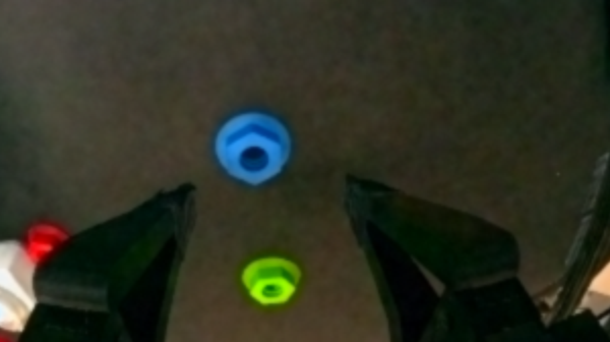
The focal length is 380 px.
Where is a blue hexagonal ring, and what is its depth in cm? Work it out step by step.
Position in the image: (275, 137)
Edge pixels: (227, 121), (278, 172)
Span in pixels = √((278 - 227)² + (172 - 121)²) = 72 px
Physical span ≈ 3.2 cm
Distance from the camera = focal length · physical span / span in pixels = 380 · 3.2 / 72 = 16.9 cm
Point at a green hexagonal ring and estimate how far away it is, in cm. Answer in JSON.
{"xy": [263, 273], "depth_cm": 20.5}
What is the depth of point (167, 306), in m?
0.109
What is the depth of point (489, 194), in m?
0.201
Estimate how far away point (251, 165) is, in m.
0.172
